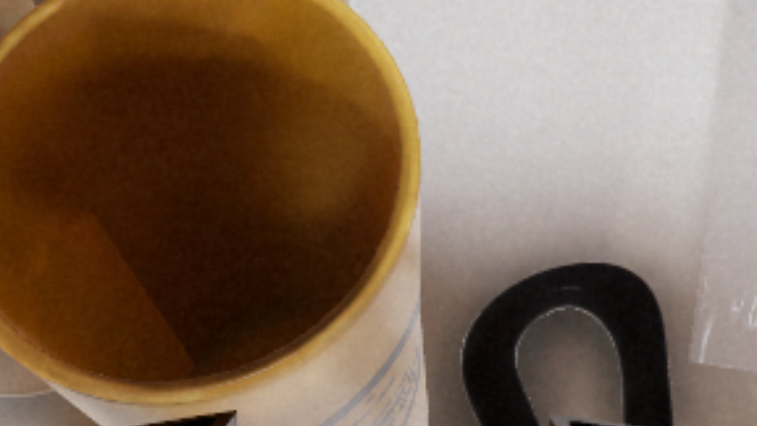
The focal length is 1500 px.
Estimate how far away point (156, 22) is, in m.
0.23
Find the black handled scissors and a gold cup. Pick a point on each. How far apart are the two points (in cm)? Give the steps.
Black handled scissors: at (513, 424), depth ~ 31.2 cm
Gold cup: at (243, 235), depth ~ 29.6 cm
Gap in the image plane ~ 6.8 cm
Depth gap = 31.2 - 29.6 = 1.6 cm
Distance = sqrt(gap in the image plane**2 + depth gap**2) = sqrt(6.8**2 + 1.6**2) = 7.0 cm
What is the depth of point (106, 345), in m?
0.27
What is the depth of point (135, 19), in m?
0.23
